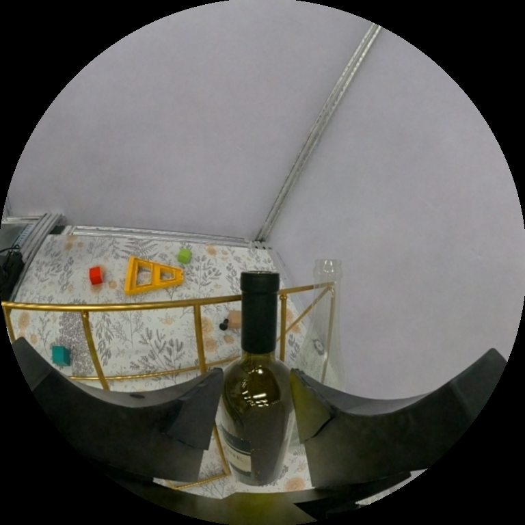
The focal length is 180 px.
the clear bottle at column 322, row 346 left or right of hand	right
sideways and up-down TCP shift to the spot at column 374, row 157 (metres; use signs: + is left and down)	[-0.248, -0.197]
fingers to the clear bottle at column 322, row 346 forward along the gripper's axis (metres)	0.051
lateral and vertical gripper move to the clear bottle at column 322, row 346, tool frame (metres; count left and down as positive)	[-0.066, 0.043]
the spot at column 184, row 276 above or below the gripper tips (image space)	above
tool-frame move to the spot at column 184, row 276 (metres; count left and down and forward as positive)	[0.173, 0.076, 0.274]
